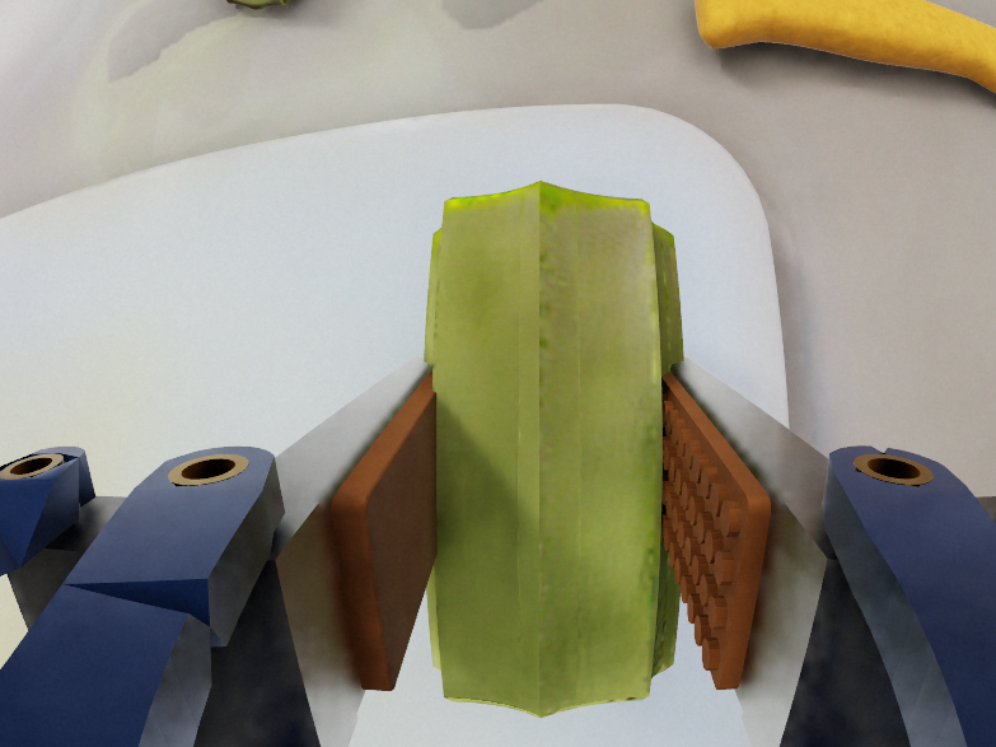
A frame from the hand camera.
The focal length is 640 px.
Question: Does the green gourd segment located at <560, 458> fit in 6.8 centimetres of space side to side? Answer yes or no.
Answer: Yes

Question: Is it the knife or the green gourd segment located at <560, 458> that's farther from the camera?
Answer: The knife

